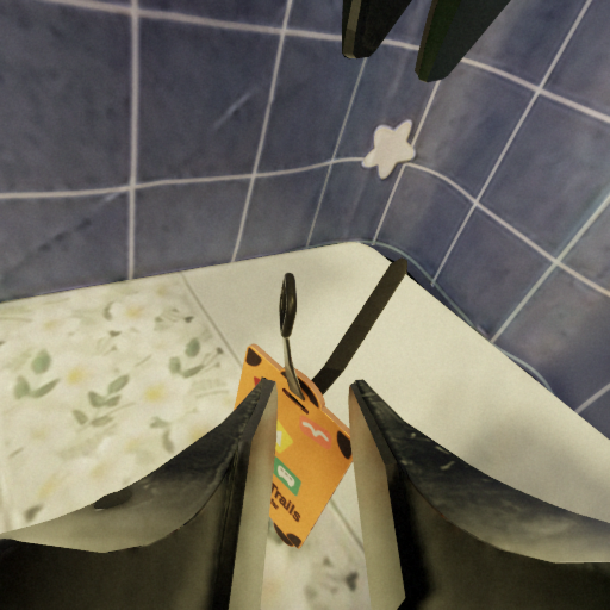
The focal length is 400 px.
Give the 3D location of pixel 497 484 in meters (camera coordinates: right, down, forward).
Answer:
(0.029, 0.027, 0.061)

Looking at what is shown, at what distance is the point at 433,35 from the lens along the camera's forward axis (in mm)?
103

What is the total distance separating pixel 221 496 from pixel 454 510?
36 mm

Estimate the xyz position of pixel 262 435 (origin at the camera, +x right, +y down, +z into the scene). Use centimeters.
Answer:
(-1.0, 3.1, 9.4)

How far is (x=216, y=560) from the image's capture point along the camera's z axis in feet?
0.203

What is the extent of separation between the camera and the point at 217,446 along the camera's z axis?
0.079 metres

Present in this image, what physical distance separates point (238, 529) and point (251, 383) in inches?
4.72

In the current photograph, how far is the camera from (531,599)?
30mm

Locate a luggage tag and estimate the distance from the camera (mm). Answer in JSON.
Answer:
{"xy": [299, 466], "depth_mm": 182}

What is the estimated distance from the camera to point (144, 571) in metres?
0.035

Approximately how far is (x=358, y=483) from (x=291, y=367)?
42 millimetres

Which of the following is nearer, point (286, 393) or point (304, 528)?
point (286, 393)

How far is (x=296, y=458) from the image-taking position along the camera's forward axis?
0.182 metres

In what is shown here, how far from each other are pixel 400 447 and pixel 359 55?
11.7 centimetres

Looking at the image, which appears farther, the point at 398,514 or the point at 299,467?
the point at 299,467

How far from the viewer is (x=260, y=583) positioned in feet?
0.317

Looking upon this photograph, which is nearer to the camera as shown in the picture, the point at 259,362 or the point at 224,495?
the point at 224,495

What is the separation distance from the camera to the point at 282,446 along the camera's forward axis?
0.611 feet
